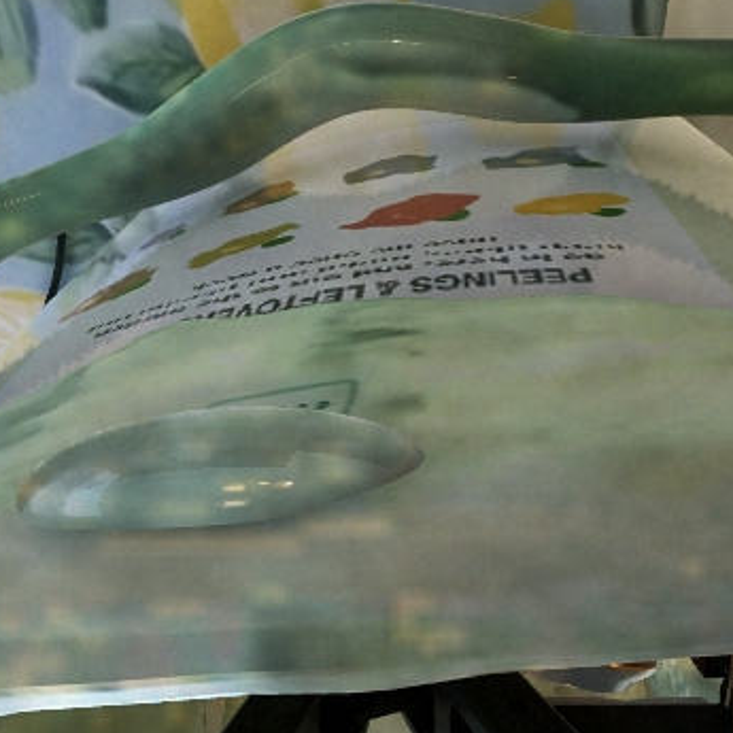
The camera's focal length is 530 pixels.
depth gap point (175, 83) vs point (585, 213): 0.118 m
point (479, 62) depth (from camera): 0.130 m
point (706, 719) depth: 0.069 m
